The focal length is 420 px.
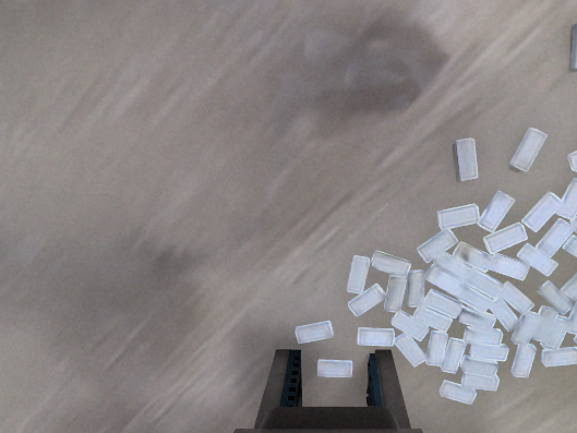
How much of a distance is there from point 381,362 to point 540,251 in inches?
2.55

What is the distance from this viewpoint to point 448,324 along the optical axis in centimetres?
14.1

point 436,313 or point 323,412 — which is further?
point 436,313

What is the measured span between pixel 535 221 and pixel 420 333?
0.174 ft

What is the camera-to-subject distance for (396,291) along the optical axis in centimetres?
13.9

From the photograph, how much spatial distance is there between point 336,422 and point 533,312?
105 mm

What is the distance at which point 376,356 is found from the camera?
147 millimetres

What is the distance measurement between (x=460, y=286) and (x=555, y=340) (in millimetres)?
41

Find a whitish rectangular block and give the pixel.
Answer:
[346,371]

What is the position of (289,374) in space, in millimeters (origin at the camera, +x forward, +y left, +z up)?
(140, -1, -52)

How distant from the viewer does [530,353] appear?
0.462 feet

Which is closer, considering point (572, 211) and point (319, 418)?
point (319, 418)

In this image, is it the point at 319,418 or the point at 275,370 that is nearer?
the point at 319,418

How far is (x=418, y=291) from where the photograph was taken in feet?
0.454

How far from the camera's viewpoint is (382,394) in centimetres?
12.9

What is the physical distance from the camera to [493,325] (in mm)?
139

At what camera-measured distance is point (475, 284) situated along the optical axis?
13.6 cm

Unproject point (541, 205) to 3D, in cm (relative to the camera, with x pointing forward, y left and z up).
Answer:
(12.6, -8.0, 0.3)
